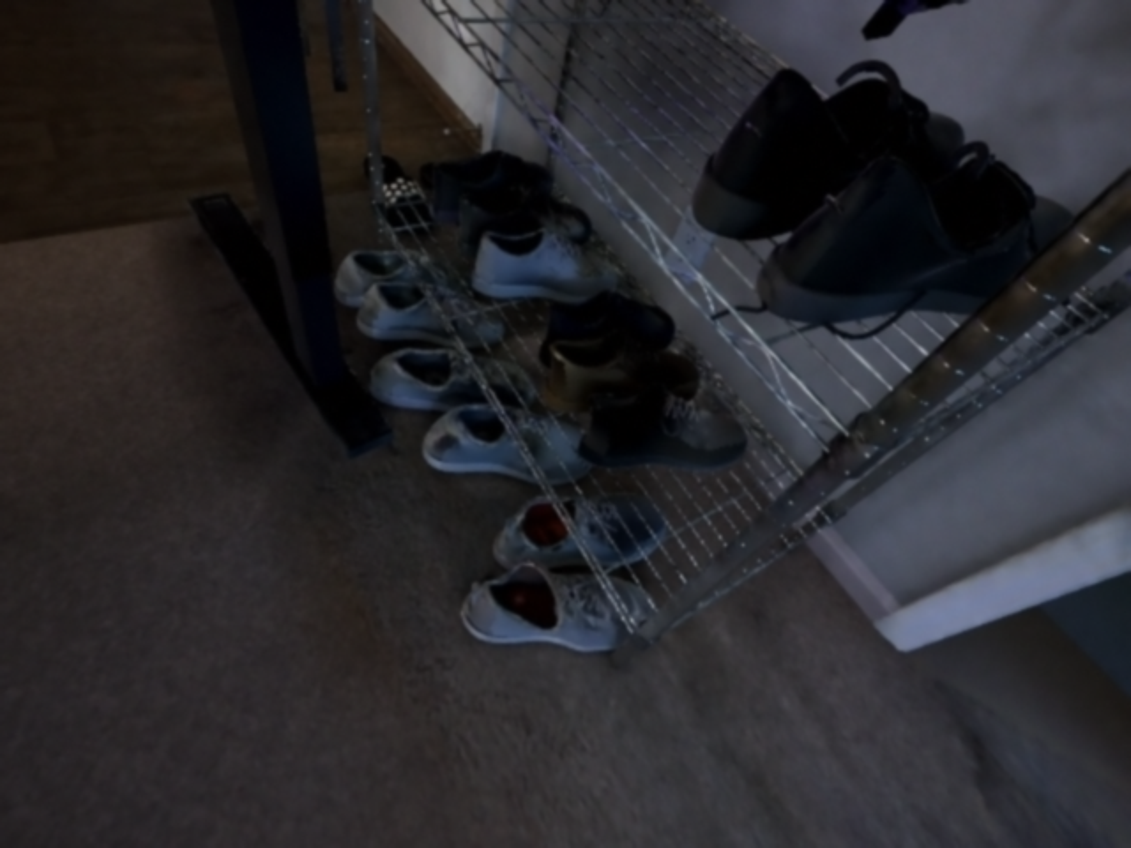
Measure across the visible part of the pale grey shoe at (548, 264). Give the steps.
Actual size ≈ 24.3 cm
Endpoints: (477, 260), (613, 268)
Size in the image = √((613 − 477)² + (268 − 260)²) = 136 px
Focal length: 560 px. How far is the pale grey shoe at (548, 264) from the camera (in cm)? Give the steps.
Distance = focal length × actual size ÷ size in the image = 560 × 24.3 ÷ 136 = 100.1 cm
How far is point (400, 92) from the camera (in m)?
1.604
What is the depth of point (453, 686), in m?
0.745
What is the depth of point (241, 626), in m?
0.732
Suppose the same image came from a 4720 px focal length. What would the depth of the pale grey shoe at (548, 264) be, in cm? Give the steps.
Distance = focal length × actual size ÷ size in the image = 4720 × 24.3 ÷ 136 = 843.4 cm
